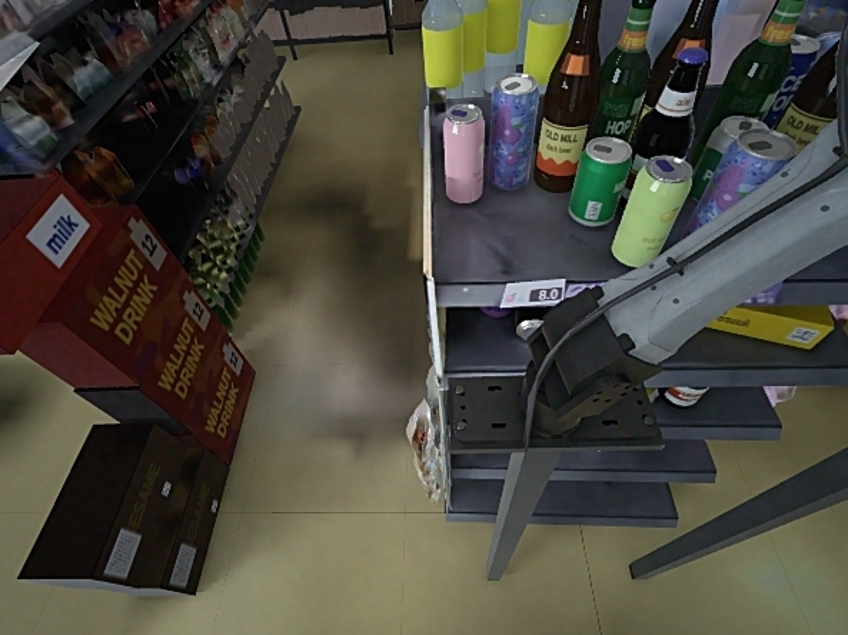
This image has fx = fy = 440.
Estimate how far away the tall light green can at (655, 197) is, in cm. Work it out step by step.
Physical span ≈ 14.6 cm
Opposite edges: (624, 264), (675, 157)
Span in pixels = √((675 - 624)² + (264 - 157)²) = 119 px
Distance from the camera = focal length × physical span / span in pixels = 440 × 14.6 / 119 = 54.0 cm
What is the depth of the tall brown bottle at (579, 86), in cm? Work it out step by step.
Physical span ≈ 6.9 cm
Opposite edges: (549, 79), (600, 91)
Span in pixels = √((600 - 549)² + (91 - 79)²) = 52 px
Distance from the camera = focal length × physical span / span in pixels = 440 × 6.9 / 52 = 58.4 cm
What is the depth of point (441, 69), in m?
0.770
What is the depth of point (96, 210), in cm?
127.7
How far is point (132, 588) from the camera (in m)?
1.307
